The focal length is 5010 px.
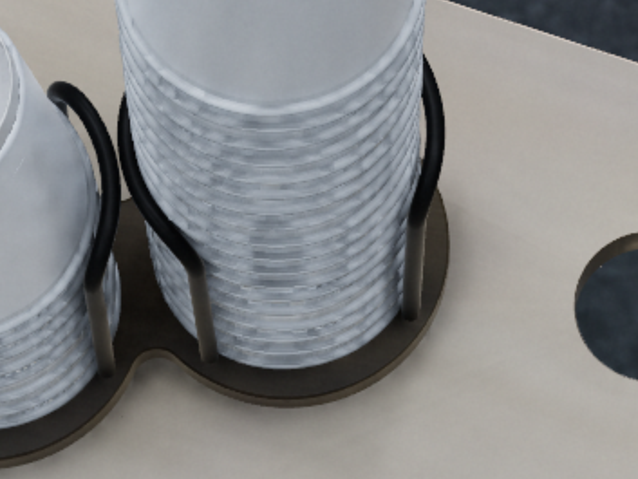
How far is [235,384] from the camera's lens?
164.1 cm

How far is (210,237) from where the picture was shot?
153.1cm

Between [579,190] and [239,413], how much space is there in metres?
0.14

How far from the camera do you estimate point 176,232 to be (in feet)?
5.04

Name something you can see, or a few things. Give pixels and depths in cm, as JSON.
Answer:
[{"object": "dark brown double cup holder", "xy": [423, 286], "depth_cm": 164.9}]

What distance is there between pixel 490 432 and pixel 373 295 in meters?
0.08

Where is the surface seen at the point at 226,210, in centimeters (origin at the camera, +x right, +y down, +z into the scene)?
(-2.8, -0.9, 150.0)

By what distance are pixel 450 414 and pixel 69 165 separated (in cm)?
19.1

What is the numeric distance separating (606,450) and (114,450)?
161mm

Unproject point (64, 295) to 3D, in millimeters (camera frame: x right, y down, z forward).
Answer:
(-79, 17, 1557)

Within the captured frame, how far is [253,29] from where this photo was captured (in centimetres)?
136.6

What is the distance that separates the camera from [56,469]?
1648mm

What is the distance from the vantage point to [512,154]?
167.5 centimetres

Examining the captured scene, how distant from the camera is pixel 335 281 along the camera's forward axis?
61.84 inches

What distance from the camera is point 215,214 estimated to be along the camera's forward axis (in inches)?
59.11
